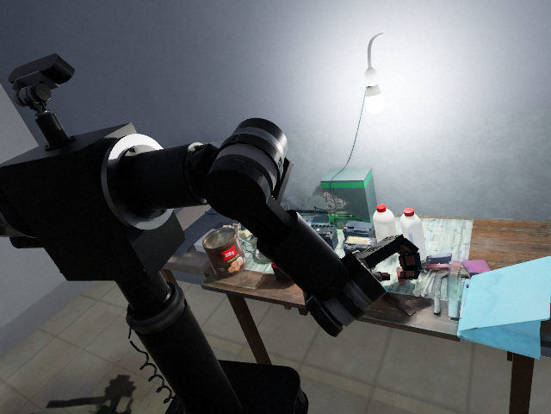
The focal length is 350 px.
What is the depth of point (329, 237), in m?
1.432
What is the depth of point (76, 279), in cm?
93.6
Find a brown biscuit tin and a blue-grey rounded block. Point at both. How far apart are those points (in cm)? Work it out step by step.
Brown biscuit tin: at (233, 254), depth ≈ 147.1 cm
Blue-grey rounded block: at (443, 260), depth ≈ 122.5 cm
Gap in the image plane ≈ 76.7 cm
Depth gap = 147.1 − 122.5 = 24.6 cm
Straight-line distance = √(gap in the image plane² + depth gap²) = √(76.7² + 24.6²) = 80.5 cm
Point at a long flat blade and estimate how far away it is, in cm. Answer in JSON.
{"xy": [453, 312], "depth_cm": 104.0}
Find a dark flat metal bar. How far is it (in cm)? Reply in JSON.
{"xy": [405, 306], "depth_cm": 111.2}
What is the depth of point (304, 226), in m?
0.669
